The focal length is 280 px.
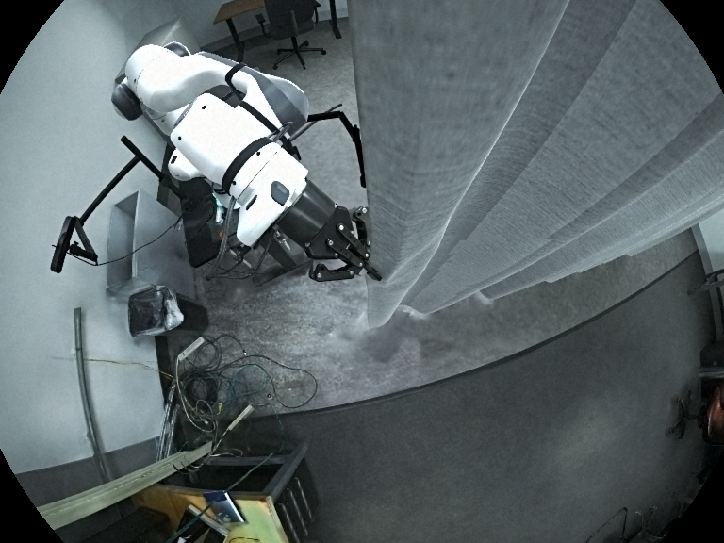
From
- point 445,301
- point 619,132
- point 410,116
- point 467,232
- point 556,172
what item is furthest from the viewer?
point 445,301

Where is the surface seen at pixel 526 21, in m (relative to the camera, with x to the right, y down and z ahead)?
(0.064, -0.097, 0.062)

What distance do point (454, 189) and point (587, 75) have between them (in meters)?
0.20

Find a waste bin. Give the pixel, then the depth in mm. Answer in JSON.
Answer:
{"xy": [177, 313], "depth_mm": 1338}

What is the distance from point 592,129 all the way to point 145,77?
64.7 cm

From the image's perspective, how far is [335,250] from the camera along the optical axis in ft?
1.19

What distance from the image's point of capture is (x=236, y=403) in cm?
162.9

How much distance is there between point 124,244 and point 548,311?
3068mm

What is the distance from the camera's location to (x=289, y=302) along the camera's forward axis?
1.81 metres

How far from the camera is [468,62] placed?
0.280ft

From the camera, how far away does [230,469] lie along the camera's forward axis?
51.14 inches

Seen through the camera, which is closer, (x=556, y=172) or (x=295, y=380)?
(x=556, y=172)

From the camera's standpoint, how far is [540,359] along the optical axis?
164.0 centimetres

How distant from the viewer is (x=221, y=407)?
5.261ft

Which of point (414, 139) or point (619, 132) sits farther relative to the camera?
point (619, 132)

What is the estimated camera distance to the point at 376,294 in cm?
66.5

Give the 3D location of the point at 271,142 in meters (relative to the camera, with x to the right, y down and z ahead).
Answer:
(-0.107, -0.153, 0.295)

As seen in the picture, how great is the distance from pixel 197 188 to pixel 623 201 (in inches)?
56.85
